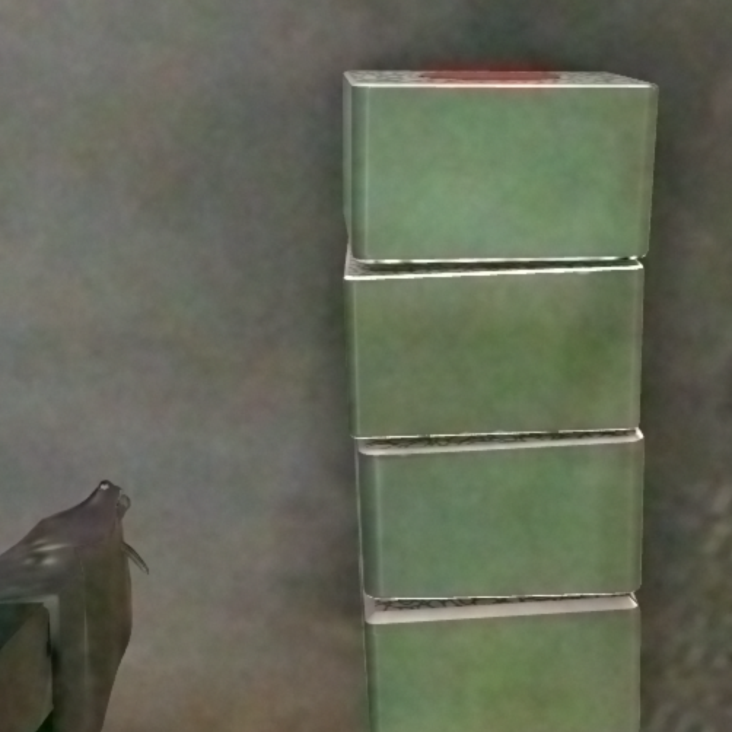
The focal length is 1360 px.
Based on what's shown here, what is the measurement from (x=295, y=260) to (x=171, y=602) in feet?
0.196

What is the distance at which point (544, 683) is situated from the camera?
0.596 ft

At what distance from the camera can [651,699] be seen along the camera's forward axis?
0.735 ft

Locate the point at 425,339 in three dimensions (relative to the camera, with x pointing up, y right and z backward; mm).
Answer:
(3, 7, -169)

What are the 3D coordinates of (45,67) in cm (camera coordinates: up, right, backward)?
(4.2, -4.6, -19.7)

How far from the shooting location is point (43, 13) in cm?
19.5

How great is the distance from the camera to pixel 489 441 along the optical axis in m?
0.175

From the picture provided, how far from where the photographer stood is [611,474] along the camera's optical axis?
17.4cm

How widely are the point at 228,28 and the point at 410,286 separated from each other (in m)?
0.054

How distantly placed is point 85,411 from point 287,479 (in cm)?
3.3

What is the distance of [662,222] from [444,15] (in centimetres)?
4.4

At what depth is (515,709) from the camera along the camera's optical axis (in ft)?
0.599

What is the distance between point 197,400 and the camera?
0.687 ft

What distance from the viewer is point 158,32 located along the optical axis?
0.196 metres

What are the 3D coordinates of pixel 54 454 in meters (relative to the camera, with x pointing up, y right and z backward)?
(-0.014, -0.049, -0.211)

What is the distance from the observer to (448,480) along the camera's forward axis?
0.174m
